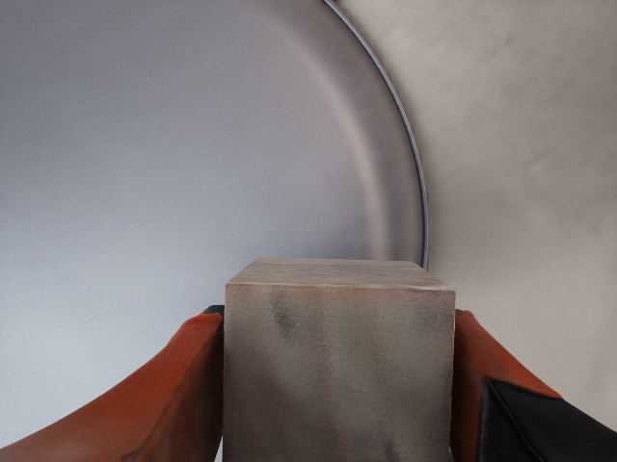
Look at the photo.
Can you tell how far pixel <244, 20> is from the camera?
Roughly 183 mm from the viewpoint.

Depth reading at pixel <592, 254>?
It's about 203 mm away.

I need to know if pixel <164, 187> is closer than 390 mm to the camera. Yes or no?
Yes.

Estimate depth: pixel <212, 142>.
It's 188 mm away.

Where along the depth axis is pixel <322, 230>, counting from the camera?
Somewhere near 189 mm.

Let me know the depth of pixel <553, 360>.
The depth is 208 mm.

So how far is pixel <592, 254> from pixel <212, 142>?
Best guess: 159 mm.

